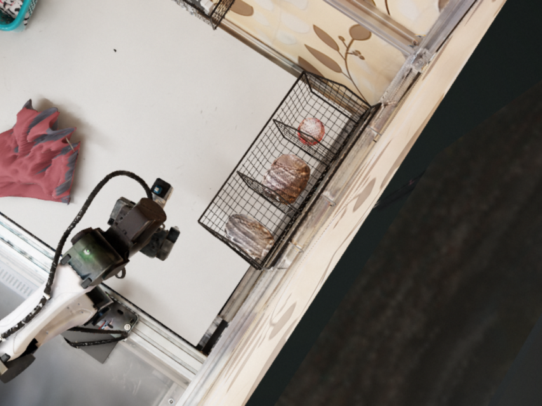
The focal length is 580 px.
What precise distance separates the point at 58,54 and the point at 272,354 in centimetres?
120.8

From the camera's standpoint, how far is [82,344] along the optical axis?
132.6cm

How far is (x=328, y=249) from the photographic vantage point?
608 millimetres

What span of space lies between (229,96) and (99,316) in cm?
61.9

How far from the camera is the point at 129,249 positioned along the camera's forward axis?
1.00m

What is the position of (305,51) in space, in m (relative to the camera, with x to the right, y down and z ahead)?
(0.085, -0.370, 1.412)

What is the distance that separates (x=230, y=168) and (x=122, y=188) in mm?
271

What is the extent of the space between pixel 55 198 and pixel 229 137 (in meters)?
0.44

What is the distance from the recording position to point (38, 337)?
3.425 ft

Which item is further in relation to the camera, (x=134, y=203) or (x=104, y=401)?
(x=104, y=401)

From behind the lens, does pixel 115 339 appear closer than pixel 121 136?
Yes

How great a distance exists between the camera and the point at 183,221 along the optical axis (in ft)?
4.61

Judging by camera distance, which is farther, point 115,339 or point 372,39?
point 115,339

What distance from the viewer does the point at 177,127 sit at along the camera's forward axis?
56.75 inches

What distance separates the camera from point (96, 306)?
1.21 metres

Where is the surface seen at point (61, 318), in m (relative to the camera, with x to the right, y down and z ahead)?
(-0.406, 0.224, 1.115)

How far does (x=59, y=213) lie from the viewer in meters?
1.40

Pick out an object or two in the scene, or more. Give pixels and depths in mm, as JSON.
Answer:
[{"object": "black wire basket", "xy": [227, 241], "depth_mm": 994}, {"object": "teal plastic basket", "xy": [17, 24], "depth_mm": 1353}]
